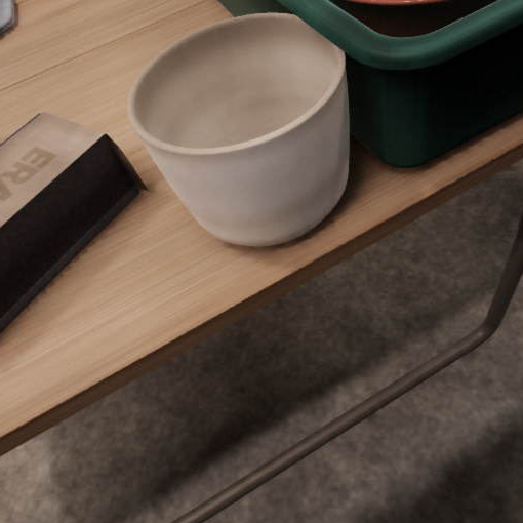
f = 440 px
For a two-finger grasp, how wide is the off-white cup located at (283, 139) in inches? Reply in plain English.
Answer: Just about 3.4 inches.
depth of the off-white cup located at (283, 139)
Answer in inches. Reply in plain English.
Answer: About 6.5 inches.
